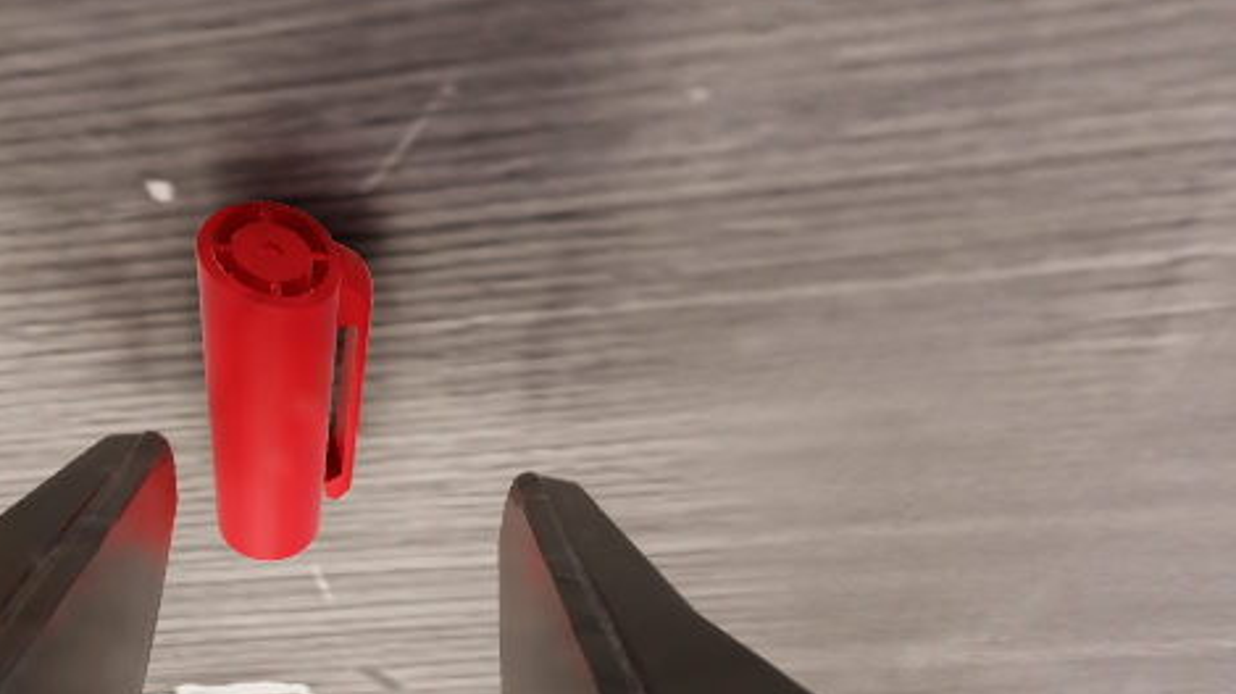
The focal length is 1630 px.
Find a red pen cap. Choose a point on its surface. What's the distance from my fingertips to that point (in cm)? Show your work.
Where the fingertips would meet: at (345, 446), depth ≈ 14.7 cm
Red pen cap: at (282, 379), depth ≈ 14.1 cm
Ahead = object depth - fingertip depth = 14.1 - 14.7 = -0.6 cm
Right of the fingertips ≈ -0.5 cm
Down from the fingertips ≈ -0.6 cm
Straight-line distance = √(ahead² + right² + down²) = √((-0.6)² + (-0.5)² + (-0.6)²) = 1.0 cm
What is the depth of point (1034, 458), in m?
0.165
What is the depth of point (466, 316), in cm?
15.2
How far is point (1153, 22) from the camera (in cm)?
12.1
